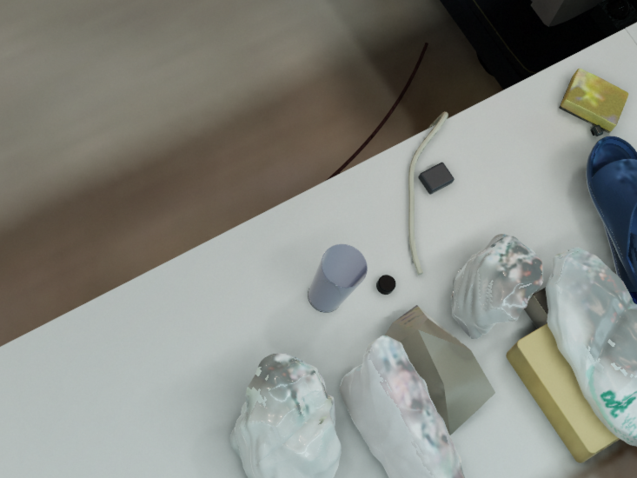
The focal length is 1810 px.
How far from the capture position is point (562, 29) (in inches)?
153.62

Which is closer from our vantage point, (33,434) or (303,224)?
(33,434)

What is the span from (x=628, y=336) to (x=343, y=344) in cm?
44.0

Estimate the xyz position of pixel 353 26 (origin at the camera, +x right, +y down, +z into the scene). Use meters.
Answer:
(0.076, -0.463, 3.940)

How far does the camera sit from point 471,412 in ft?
9.175

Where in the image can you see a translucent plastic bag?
(487, 286)

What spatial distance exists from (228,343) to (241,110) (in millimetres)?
1107

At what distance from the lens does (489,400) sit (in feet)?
9.309

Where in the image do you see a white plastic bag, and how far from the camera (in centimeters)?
[404, 432], 264.6 centimeters

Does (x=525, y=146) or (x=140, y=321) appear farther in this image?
(x=525, y=146)

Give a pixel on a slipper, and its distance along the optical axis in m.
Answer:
[621, 193], 2.928 m

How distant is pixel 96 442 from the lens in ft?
8.731

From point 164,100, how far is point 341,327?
108.4cm

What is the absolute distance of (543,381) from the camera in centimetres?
280.9

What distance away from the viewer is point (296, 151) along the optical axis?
3.785 metres

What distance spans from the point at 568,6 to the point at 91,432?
1.644m

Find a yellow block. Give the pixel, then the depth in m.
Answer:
(607, 98), 3.073 m

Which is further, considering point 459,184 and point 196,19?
point 196,19

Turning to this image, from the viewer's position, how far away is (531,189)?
118.43 inches

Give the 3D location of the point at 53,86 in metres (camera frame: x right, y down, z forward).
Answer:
(-0.543, -0.313, 3.712)

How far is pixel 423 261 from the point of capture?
290.7cm
